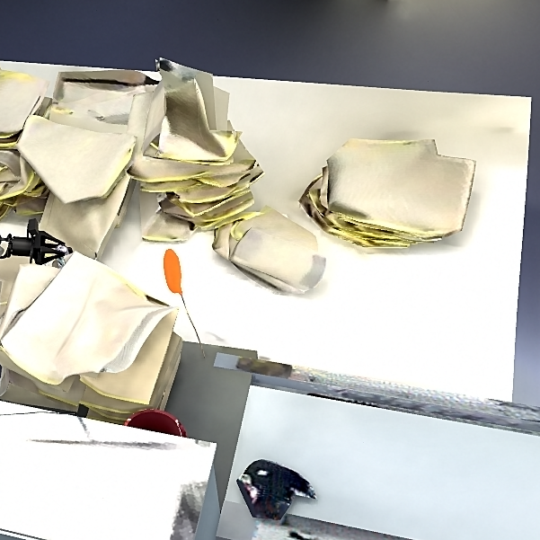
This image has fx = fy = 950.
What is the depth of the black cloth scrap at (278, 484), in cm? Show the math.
Physical span ≈ 15.1 cm
Endpoints: (246, 502), (298, 473)
Apparent span = √((298 - 246)² + (502 - 473)²) = 60 px
Depth = focal length · physical span / apparent span = 950 · 15.1 / 60 = 239.1 cm
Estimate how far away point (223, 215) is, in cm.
293.9
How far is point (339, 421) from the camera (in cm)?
244.1
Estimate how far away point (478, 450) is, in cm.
234.9
